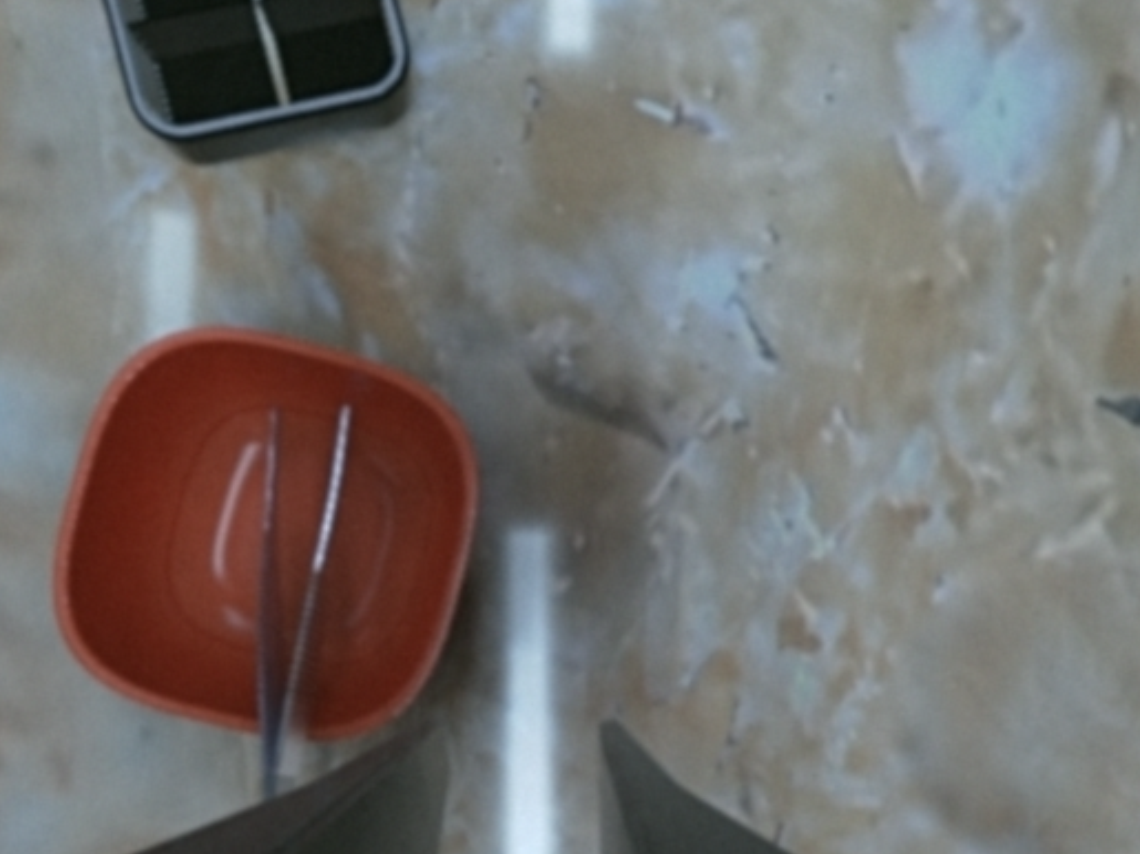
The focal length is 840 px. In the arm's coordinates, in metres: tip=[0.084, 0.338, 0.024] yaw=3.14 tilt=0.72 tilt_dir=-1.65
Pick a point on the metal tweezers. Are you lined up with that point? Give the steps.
Metal tweezers: pixel (282, 768)
Where the gripper would land if lowered vertically: (523, 648)
Offset right in the picture ≈ -0.053 m
Offset up in the picture ≈ -0.020 m
Picture right, in the arm's axes = (cos(yaw), sin(yaw)) = (cos(3.14), sin(3.14)) = (-1.000, 0.002)
Picture up, in the arm's axes = (-sin(yaw), cos(yaw)) = (-0.002, -1.000)
Move = offset right × picture right + offset up × picture up = -0.053 × (-1.000, 0.002) + (-0.020) × (-0.002, -1.000) = (0.053, 0.020) m
Goal = tip + move = (0.084, 0.338) + (0.053, 0.020) = (0.137, 0.358) m
Distance to move = √(0.053² + 0.020²) = 0.057 m
Lined up (within 0.02 m)? 0.057 ≥ 0.02, so no
